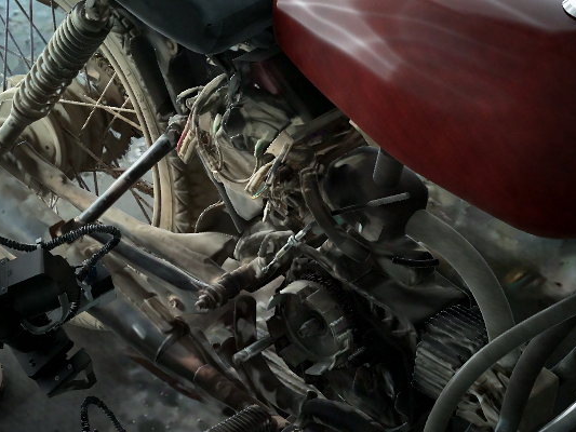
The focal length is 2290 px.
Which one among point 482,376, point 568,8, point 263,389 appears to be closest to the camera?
point 568,8

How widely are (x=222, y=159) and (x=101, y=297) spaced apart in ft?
0.729

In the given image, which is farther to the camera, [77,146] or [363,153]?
[77,146]

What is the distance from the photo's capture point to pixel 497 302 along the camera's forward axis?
8.431 ft

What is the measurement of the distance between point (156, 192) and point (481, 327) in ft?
1.584

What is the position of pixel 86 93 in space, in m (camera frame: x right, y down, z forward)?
(-0.261, -0.159, 2.970)

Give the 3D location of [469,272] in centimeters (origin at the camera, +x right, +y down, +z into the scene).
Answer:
(20.4, 6.4, 256.9)

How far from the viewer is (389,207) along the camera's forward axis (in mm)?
2564

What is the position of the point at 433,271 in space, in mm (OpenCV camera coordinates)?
(172, 66, 2703)

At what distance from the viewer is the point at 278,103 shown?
2.582m

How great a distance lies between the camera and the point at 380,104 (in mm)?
2387

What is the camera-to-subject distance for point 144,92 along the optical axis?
279.1 cm

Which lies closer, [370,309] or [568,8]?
[568,8]

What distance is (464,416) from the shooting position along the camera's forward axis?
102.87 inches

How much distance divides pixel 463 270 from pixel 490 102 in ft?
1.136

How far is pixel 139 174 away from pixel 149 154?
1.29 inches

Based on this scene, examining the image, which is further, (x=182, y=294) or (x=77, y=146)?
(x=77, y=146)

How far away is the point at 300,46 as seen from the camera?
2.503 m

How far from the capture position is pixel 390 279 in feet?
8.820

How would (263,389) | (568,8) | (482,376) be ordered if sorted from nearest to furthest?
(568,8)
(482,376)
(263,389)

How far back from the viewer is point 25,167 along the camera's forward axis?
2919mm

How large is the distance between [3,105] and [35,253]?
1.578 ft

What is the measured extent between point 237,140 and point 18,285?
296 millimetres
